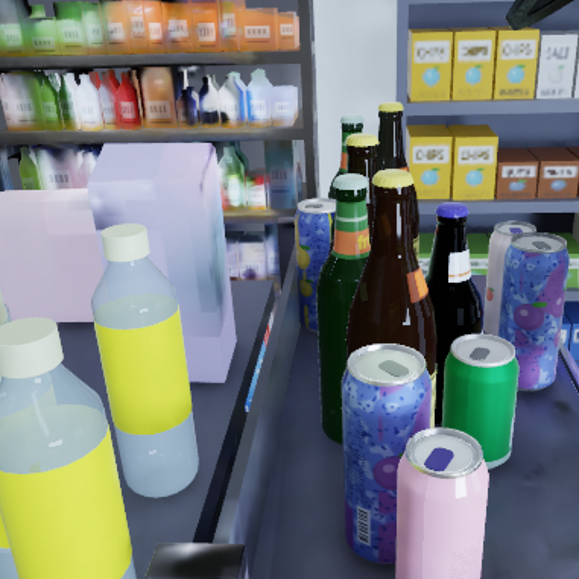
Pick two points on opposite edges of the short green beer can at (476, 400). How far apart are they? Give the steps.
True size ≈ 6.3 cm
Opposite edges: (443, 399), (514, 403)
Apparent size = sqrt((514 - 443)^2 + (403 - 399)^2) = 71 px
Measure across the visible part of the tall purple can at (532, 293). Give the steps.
True size ≈ 17.3 cm
Opposite edges: (522, 390), (540, 232)
Apparent size = sqrt((540 - 522)^2 + (390 - 232)^2) = 159 px
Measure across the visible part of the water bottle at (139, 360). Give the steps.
True size ≈ 6.7 cm
Opposite edges: (102, 366), (185, 354)
Apparent size = sqrt((185 - 102)^2 + (366 - 354)^2) = 84 px
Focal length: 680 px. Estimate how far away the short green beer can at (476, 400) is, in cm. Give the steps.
Distance from the camera = focal length * true size / apparent size = 680 * 6.3 / 71 = 60.3 cm
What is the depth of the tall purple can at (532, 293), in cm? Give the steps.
Distance from the camera = focal length * true size / apparent size = 680 * 17.3 / 159 = 74.0 cm
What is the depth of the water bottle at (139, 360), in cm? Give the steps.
Distance from the camera = focal length * true size / apparent size = 680 * 6.7 / 84 = 54.2 cm
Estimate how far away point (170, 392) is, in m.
0.573
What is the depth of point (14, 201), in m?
0.880
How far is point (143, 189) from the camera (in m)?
0.698
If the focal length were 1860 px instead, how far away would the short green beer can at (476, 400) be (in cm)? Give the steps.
Distance from the camera = focal length * true size / apparent size = 1860 * 6.3 / 71 = 165.0 cm
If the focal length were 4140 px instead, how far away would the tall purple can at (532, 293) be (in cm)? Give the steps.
Distance from the camera = focal length * true size / apparent size = 4140 * 17.3 / 159 = 450.5 cm
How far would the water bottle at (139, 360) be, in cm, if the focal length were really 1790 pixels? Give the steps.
Distance from the camera = focal length * true size / apparent size = 1790 * 6.7 / 84 = 142.8 cm
